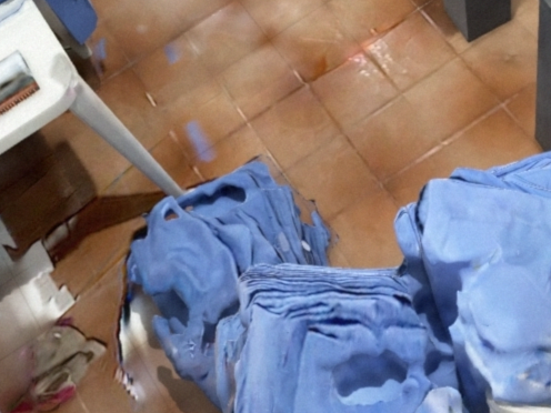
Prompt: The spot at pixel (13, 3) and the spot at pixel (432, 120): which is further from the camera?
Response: the spot at pixel (432, 120)

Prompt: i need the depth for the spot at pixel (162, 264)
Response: around 253 cm

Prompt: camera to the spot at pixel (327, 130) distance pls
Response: around 293 cm

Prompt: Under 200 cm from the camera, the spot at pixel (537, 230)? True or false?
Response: true

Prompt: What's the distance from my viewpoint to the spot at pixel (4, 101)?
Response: around 232 cm

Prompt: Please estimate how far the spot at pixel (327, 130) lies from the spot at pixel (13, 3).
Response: around 95 cm

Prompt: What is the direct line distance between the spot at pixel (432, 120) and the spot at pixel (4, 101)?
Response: around 119 cm

